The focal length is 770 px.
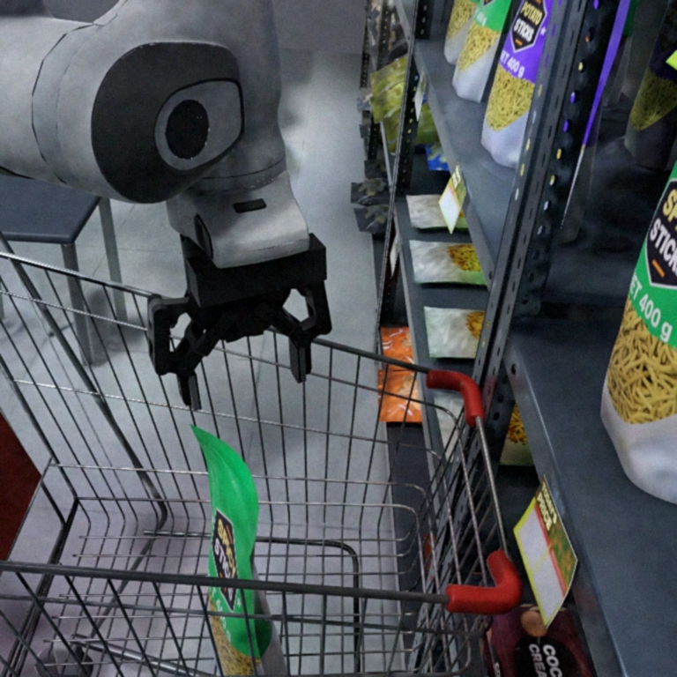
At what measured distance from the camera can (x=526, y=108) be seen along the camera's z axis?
3.401ft

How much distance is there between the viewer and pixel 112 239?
6.738ft

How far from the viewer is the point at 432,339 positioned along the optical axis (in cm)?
136.5

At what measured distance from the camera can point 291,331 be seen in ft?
2.03

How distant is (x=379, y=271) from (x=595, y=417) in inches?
70.28

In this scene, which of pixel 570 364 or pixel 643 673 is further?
pixel 570 364

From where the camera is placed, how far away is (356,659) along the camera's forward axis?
65.6cm

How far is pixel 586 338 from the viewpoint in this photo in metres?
0.75

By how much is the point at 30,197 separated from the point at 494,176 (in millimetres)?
1230

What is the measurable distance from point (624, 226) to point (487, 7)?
1.769 feet

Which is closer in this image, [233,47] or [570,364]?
[233,47]

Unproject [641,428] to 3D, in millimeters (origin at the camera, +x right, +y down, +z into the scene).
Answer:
(221, 66, 561)

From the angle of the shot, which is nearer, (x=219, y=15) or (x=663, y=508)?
(x=219, y=15)

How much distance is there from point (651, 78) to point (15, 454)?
3.294 feet

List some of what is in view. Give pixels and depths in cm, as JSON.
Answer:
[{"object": "green snack packet", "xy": [229, 488], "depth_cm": 74.2}, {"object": "wire shopping cart", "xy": [13, 467], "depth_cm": 89.1}]

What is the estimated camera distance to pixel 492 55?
1.29m

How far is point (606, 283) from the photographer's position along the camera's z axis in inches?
32.56

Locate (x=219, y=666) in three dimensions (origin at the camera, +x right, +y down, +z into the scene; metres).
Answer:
(-0.100, 0.276, 0.645)
